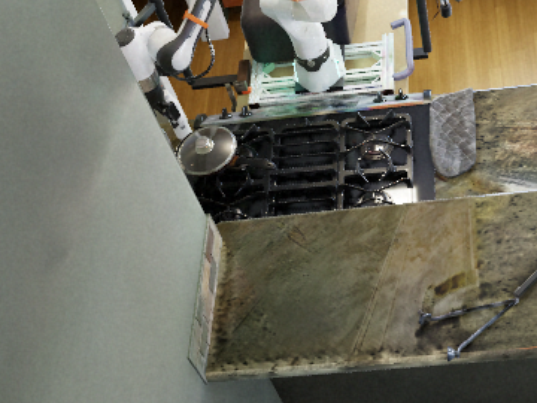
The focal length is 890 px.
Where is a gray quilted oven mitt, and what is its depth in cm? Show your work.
Position in the image: (457, 130)
Opposite edges: (429, 133), (475, 133)
Size in the image = 475 - 429 = 46 px
Real size ≈ 14.2 cm
Distance = focal length × real size / size in the image = 890 × 14.2 / 46 = 274.7 cm
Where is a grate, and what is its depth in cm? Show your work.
Position in the image: (366, 120)
Opposite edges: (338, 159), (411, 159)
Size in the image = 411 - 338 = 73 px
Real size ≈ 22.5 cm
Distance = focal length × real size / size in the image = 890 × 22.5 / 73 = 274.3 cm
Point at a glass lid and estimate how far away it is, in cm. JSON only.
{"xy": [200, 158], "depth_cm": 275.8}
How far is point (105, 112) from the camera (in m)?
1.782
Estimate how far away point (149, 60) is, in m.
2.544
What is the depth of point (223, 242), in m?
2.474
